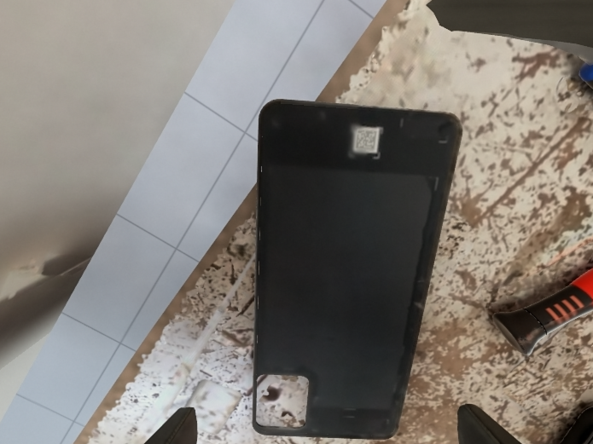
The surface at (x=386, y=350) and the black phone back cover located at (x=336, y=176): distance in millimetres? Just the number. 82
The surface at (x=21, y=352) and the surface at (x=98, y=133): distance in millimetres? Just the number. 857
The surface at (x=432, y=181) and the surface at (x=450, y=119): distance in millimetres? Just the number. 22
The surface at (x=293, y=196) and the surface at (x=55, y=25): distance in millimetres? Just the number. 488
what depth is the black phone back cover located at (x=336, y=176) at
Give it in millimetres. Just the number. 94
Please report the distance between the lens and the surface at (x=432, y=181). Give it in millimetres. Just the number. 93
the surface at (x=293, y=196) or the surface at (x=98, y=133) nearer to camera surface at (x=293, y=196)
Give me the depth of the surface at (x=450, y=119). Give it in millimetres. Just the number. 85
